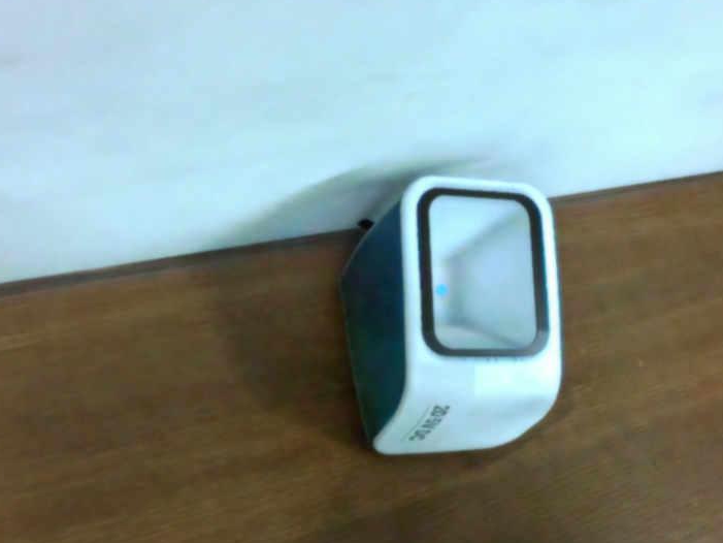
Question: How far back from the lens is the barcode scanner near x=448, y=376?
(a) 292 mm (b) 537 mm
Answer: b

Question: For this image, determine the depth of point x=581, y=328.
(a) 1236 mm (b) 673 mm
Answer: b

Question: Please tell me the depth of point x=458, y=375 as seen from the camera.
(a) 887 mm (b) 328 mm (c) 539 mm
Answer: c

Question: Which is at a greater distance from the camera, point x=200, y=138 or point x=306, y=242?
(a) point x=200, y=138 (b) point x=306, y=242
Answer: b

